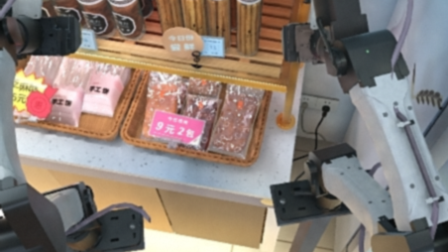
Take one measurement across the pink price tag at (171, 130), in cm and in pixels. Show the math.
Real span ≈ 14.6 cm
Edge pixels: (149, 126), (201, 137)
Span in pixels = sqrt((201 - 149)^2 + (137 - 126)^2) = 53 px
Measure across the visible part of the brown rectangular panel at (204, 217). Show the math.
Real span ≈ 32.6 cm
Edge pixels: (166, 211), (262, 228)
Span in pixels = sqrt((262 - 166)^2 + (228 - 211)^2) = 97 px
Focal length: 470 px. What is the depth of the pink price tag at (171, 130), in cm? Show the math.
Depth = focal length * real span / span in pixels = 470 * 14.6 / 53 = 129.5 cm
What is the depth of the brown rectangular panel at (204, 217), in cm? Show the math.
Depth = focal length * real span / span in pixels = 470 * 32.6 / 97 = 158.0 cm
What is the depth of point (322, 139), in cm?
217.6
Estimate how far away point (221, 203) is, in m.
1.429
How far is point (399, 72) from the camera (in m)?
0.571
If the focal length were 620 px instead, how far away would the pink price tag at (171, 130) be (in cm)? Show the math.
Depth = focal length * real span / span in pixels = 620 * 14.6 / 53 = 170.8 cm
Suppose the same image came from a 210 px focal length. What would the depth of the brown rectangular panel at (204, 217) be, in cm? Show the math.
Depth = focal length * real span / span in pixels = 210 * 32.6 / 97 = 70.6 cm
